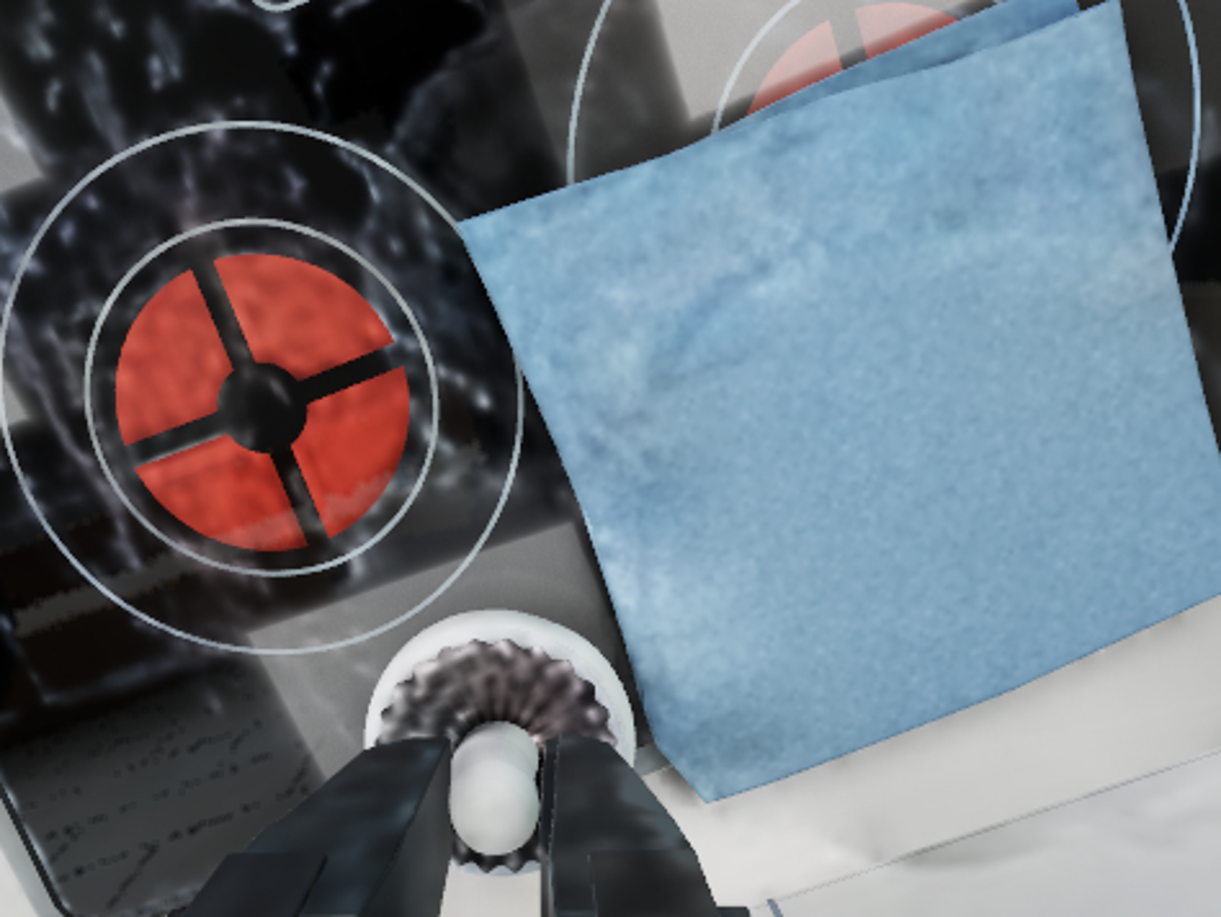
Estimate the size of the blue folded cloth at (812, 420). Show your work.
Real span ≈ 10.5 cm
Edges: (582, 509), (1176, 280)
Span in the image = √((1176 - 582)² + (509 - 280)²) = 637 px
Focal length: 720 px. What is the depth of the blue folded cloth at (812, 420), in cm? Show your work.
Depth = focal length × real span / span in the image = 720 × 10.5 / 637 = 11.9 cm
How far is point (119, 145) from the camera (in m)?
0.121
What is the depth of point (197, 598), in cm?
13.4
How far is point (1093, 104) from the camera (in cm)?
11.4
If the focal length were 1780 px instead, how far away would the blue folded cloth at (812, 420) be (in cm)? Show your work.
Depth = focal length × real span / span in the image = 1780 × 10.5 / 637 = 29.3 cm
